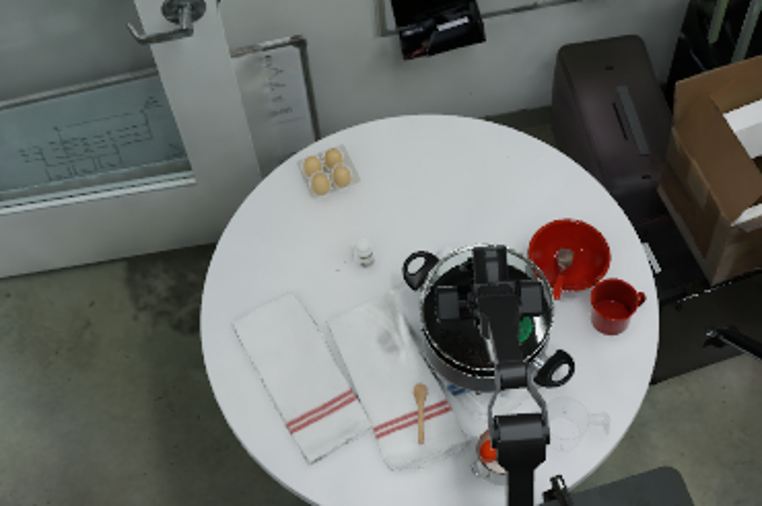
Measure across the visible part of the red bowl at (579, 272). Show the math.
True size ≈ 15.2 cm
Opposite edges: (547, 222), (594, 283)
Apparent size = sqrt((594 - 547)^2 + (283 - 222)^2) = 77 px
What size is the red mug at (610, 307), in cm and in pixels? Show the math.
True size ≈ 10.6 cm
Opposite edges: (597, 328), (627, 282)
Apparent size = sqrt((627 - 597)^2 + (328 - 282)^2) = 55 px
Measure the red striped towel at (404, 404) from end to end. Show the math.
True size ≈ 34.4 cm
Opposite edges: (356, 308), (434, 464)
Apparent size = sqrt((434 - 356)^2 + (464 - 308)^2) = 174 px
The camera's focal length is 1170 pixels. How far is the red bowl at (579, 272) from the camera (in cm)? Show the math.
Distance from the camera = focal length * true size / apparent size = 1170 * 15.2 / 77 = 231.0 cm
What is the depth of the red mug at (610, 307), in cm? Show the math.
Distance from the camera = focal length * true size / apparent size = 1170 * 10.6 / 55 = 225.5 cm
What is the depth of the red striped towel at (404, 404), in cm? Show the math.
Distance from the camera = focal length * true size / apparent size = 1170 * 34.4 / 174 = 231.3 cm
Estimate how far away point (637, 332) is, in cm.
225.1
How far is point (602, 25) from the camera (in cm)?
307.0
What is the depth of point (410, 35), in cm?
290.2
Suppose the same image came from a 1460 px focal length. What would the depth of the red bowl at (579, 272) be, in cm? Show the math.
Distance from the camera = focal length * true size / apparent size = 1460 * 15.2 / 77 = 288.2 cm
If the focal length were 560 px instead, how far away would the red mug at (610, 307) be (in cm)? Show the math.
Distance from the camera = focal length * true size / apparent size = 560 * 10.6 / 55 = 107.9 cm
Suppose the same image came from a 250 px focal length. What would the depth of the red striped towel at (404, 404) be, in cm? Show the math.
Distance from the camera = focal length * true size / apparent size = 250 * 34.4 / 174 = 49.4 cm
